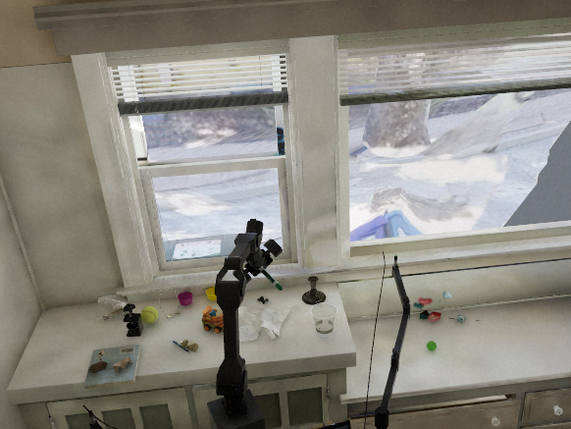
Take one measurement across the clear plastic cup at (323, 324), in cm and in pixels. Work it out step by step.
True span: about 12.8 cm
Endpoints: (323, 302), (323, 339)
Span in pixels = 339 - 302 = 37 px
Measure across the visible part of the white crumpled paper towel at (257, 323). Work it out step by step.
True span: about 15.8 cm
Endpoints: (239, 323), (282, 323)
Span in pixels = 282 - 239 = 43 px
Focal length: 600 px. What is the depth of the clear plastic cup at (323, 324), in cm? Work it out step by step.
Distance = focal length * true span / span in pixels = 600 * 12.8 / 37 = 207.6 cm
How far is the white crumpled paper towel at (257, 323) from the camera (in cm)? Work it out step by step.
Distance = focal length * true span / span in pixels = 600 * 15.8 / 43 = 220.5 cm
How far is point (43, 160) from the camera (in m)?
2.099
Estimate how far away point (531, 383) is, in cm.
225.1
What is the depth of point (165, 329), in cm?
221.7
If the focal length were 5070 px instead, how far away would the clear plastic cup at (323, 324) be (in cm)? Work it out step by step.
Distance = focal length * true span / span in pixels = 5070 * 12.8 / 37 = 1753.9 cm
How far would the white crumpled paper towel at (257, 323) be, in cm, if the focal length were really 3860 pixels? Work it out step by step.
Distance = focal length * true span / span in pixels = 3860 * 15.8 / 43 = 1418.3 cm
